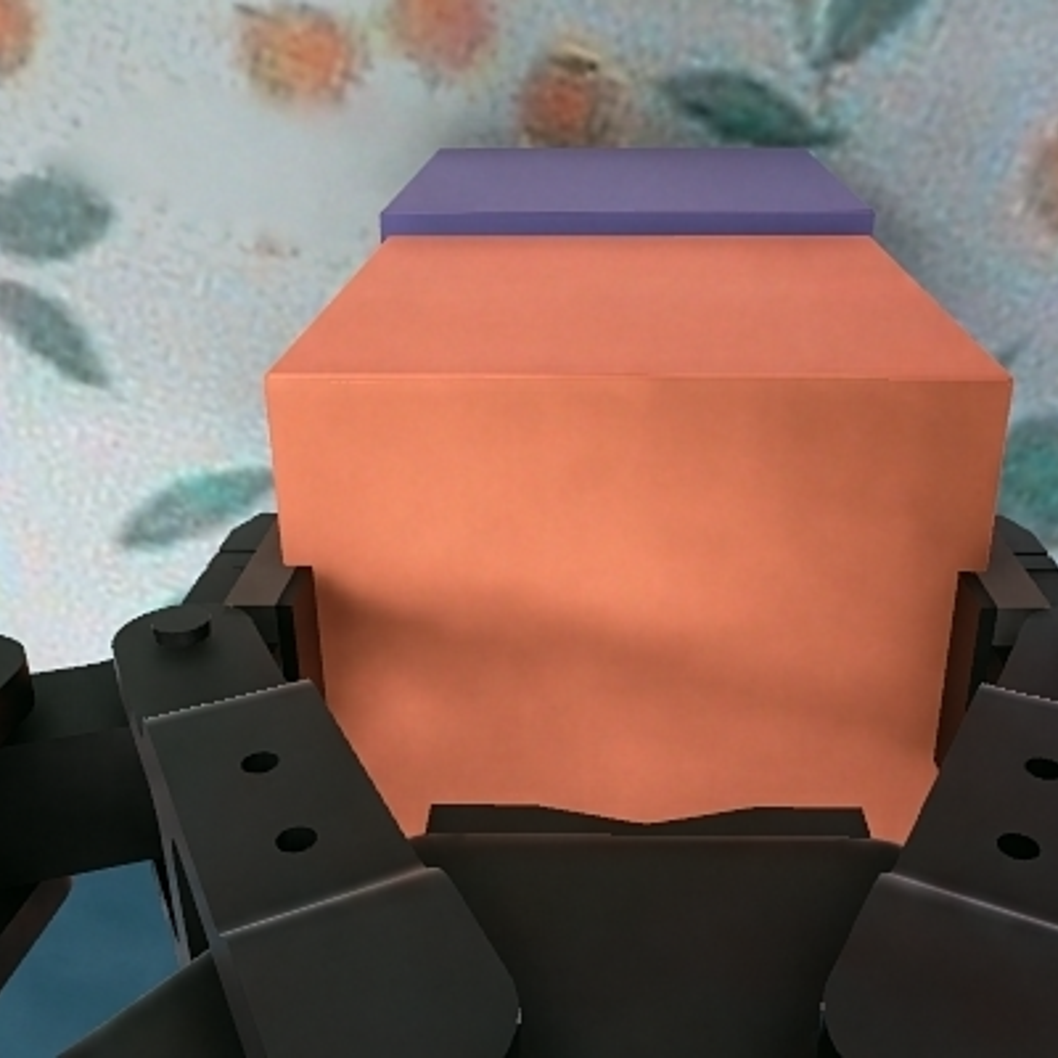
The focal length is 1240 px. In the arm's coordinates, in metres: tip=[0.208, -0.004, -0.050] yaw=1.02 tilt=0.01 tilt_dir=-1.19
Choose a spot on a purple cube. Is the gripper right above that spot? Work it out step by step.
Purple cube: pixel (559, 189)
Spot straight below the gripper: (621, 433)
Gap right in the image: about -0.010 m
Gap up in the image: about 0.034 m
Image right, in the arm's axes = (cos(yaw), sin(yaw)) = (cos(1.02), sin(1.02)) = (0.523, 0.852)
Image up, in the arm's axes = (-sin(yaw), cos(yaw)) = (-0.852, 0.523)
Move = gap right * image right + gap up * image up = -0.010 * (0.523, 0.852) + 0.034 * (-0.852, 0.523) = (-0.034, 0.009) m
Target = tip + move = (0.208, -0.004) + (-0.034, 0.009) = (0.174, 0.005) m
Length of the move = sqrt((-0.034)^2 + 0.009^2) = 0.035 m
Lined up (within 0.02 m)? 0.035 >= 0.02, so no
